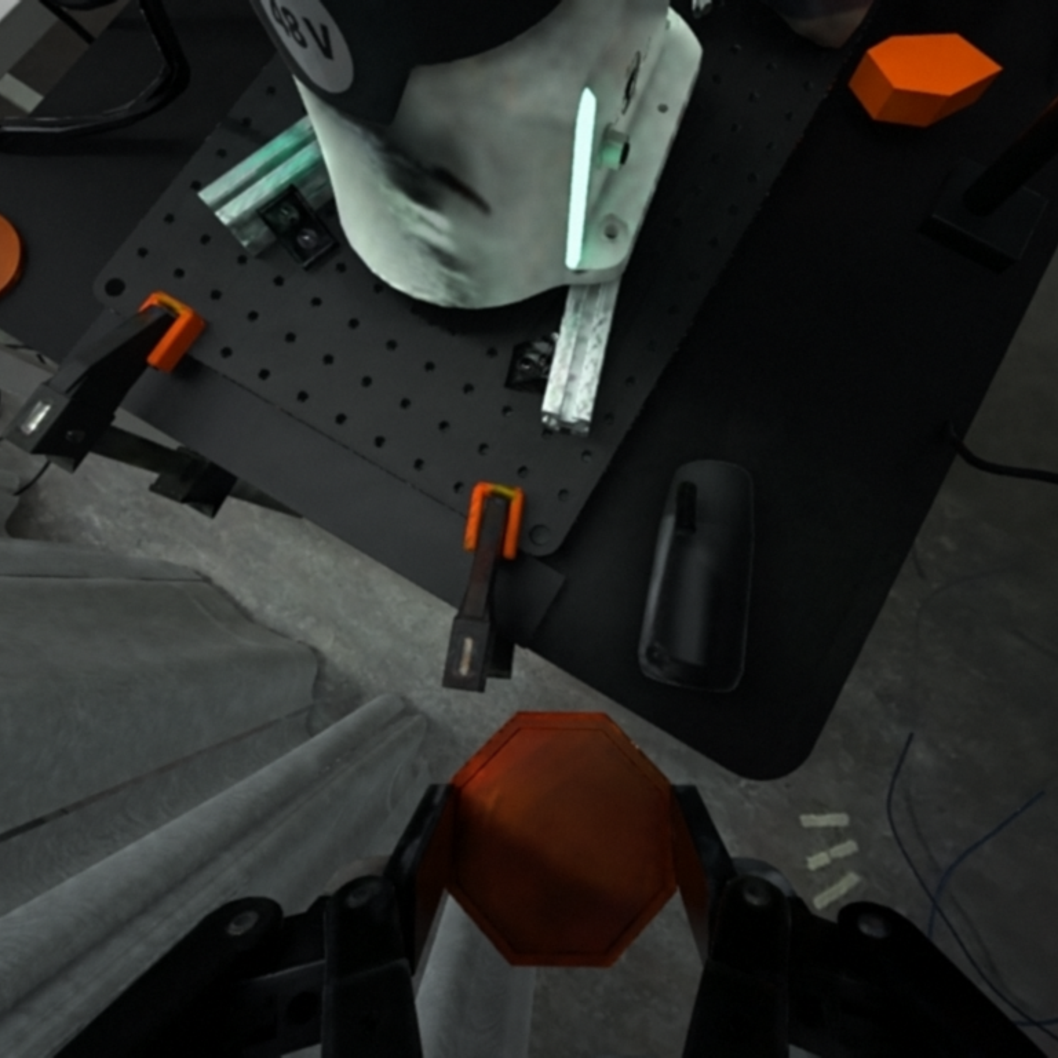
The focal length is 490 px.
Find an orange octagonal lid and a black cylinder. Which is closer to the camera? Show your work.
Orange octagonal lid: pixel (522, 799), depth ≈ 13.6 cm
Black cylinder: pixel (700, 533), depth ≈ 23.7 cm
Comparison: 13.6 < 23.7
Closer: orange octagonal lid
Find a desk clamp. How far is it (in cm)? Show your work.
Location: (477, 660)
Edges: (474, 691), (508, 486)
Apparent size = sqrt((508 - 474)^2 + (691 - 486)^2) = 208 px
Actual size ≈ 10.2 cm
Depth = focal length * actual size / apparent size = 490 * 10.2 / 208 = 24.0 cm
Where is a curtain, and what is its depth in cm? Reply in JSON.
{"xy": [46, 728], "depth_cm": 49.5}
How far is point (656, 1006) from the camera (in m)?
1.00
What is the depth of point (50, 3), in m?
0.33
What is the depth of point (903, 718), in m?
1.09
